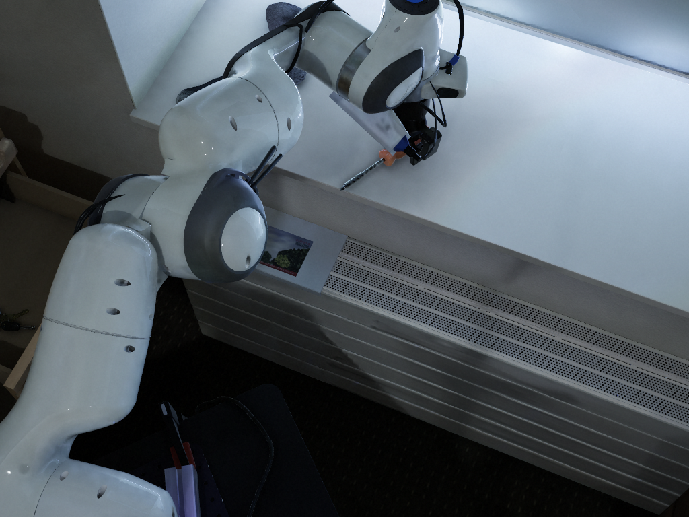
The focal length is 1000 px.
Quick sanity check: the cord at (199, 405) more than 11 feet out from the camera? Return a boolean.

False

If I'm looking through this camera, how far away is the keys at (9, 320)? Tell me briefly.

Relative to the camera, the keys at (9, 320) sits at a depth of 5.8 feet.

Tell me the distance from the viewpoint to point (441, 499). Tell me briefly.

The estimated depth of point (441, 499) from the camera is 7.1 feet.

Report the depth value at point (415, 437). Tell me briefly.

Measured from the camera, point (415, 437) is 7.3 feet away.

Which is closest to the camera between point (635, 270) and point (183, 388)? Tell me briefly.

Looking at point (635, 270) and point (183, 388), what sits nearer the lens is point (635, 270).

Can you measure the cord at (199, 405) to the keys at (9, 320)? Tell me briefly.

The 3D distance between the cord at (199, 405) and the keys at (9, 320) comes to 1.5 feet.

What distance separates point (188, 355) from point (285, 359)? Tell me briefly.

The direct distance between point (188, 355) and point (285, 359) works out to 1.1 feet.

